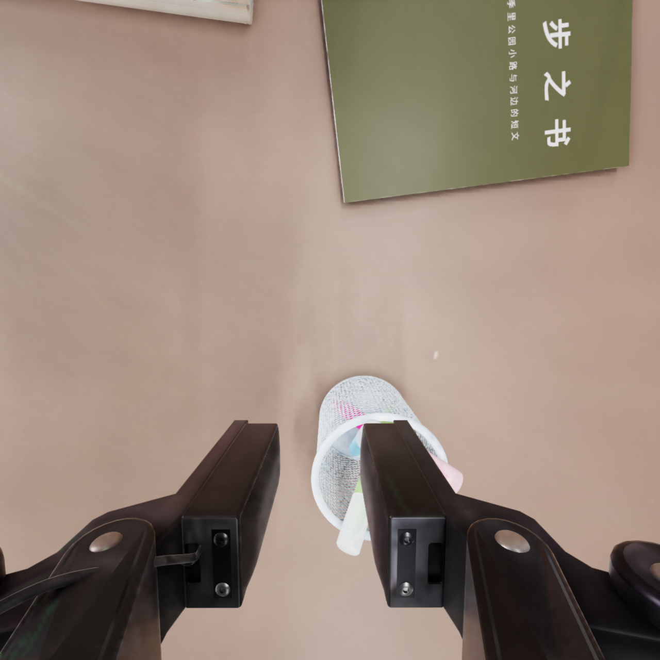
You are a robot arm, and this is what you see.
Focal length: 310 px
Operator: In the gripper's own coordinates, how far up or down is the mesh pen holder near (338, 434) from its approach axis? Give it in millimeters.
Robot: Down by 34mm
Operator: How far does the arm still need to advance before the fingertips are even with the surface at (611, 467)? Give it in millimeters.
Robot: 197mm
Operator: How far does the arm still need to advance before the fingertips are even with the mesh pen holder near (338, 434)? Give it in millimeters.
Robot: 90mm
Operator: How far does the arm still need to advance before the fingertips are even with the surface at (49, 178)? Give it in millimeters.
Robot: 172mm
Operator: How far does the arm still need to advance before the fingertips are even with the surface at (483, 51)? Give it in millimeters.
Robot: 162mm
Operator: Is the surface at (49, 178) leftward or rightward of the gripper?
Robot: Left
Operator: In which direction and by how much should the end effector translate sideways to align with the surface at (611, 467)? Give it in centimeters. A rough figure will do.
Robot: Right by 28cm
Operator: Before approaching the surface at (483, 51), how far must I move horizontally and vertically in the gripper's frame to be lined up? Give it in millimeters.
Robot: Right by 124mm, then up by 245mm
